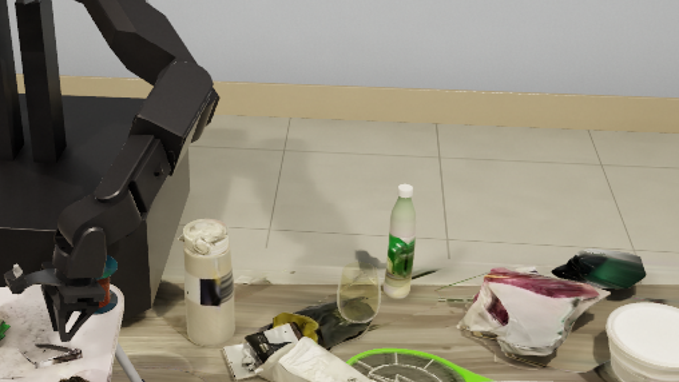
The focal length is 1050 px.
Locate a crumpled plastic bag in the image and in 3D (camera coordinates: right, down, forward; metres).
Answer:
[515,306], at (0.322, 0.214, 2.005)

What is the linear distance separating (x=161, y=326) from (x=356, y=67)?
1075 millimetres

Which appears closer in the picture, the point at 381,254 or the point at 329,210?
the point at 381,254

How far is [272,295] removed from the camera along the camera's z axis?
2181mm

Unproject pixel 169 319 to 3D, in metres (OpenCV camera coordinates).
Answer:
(-0.342, 0.260, 2.091)

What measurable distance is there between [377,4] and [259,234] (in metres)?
0.76

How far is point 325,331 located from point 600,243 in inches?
28.21

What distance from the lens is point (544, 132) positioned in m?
2.90

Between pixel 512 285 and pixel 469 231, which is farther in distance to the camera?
pixel 469 231

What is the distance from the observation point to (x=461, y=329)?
6.932ft

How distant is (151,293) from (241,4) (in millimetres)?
1018

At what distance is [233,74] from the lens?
2884 mm

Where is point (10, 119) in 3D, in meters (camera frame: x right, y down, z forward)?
(-0.679, -0.148, 2.105)

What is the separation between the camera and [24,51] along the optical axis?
6.617 feet

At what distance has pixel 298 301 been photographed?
2169 millimetres

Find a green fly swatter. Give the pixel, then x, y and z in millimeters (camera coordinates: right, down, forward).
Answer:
[401,371], at (112, 332, 1959)

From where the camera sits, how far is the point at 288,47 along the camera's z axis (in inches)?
111.85

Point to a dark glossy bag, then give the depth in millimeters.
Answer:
(598, 265), 2154 millimeters

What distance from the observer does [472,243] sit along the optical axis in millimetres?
2392
